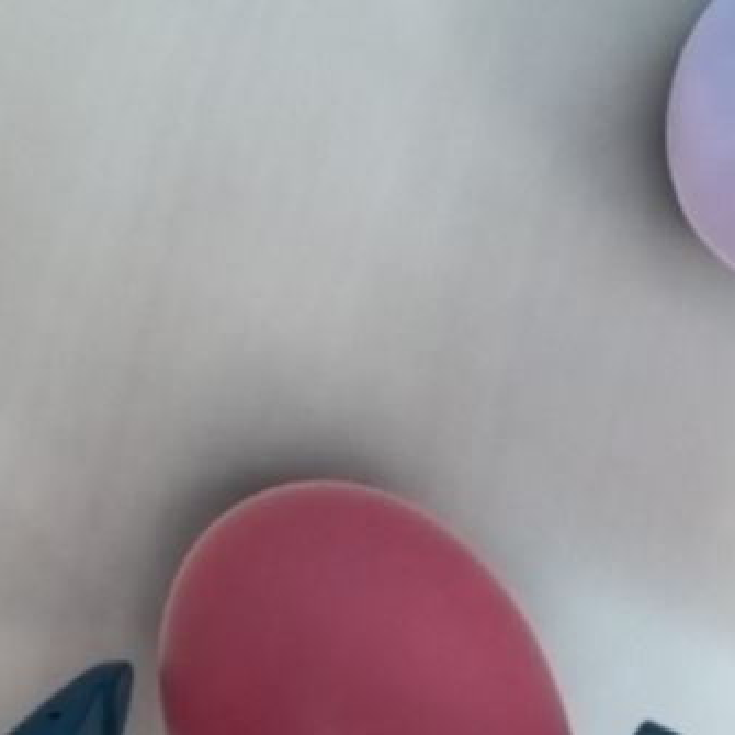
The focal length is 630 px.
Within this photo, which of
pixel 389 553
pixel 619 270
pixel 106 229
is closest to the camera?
pixel 389 553

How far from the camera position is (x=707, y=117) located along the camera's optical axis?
4.22 inches

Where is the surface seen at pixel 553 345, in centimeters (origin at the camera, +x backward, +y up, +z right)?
(-12.8, 0.6, 3.5)

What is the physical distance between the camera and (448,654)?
7.7 centimetres

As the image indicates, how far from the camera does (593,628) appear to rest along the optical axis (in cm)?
13.5

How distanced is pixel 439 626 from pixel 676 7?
12.9 cm

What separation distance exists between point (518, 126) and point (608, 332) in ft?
0.145

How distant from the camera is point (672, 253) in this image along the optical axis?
0.437 ft

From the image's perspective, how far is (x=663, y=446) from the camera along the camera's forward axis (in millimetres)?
136

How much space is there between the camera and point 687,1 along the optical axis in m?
0.129

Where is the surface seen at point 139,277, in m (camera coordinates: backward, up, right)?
(-0.105, 0.016, -0.040)

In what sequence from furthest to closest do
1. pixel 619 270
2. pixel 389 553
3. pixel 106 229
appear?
pixel 619 270 → pixel 106 229 → pixel 389 553

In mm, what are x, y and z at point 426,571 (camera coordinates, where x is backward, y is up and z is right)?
(-82, -23, 6)

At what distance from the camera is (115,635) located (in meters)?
0.110

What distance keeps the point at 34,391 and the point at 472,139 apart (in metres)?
0.092

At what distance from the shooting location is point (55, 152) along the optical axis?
98mm

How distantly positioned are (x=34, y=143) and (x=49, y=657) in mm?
85

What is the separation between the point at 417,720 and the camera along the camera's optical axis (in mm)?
74

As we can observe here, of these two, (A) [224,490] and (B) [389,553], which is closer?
(B) [389,553]

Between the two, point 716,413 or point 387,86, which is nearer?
point 387,86

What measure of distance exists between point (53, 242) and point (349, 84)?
0.200 ft

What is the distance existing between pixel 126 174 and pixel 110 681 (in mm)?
77
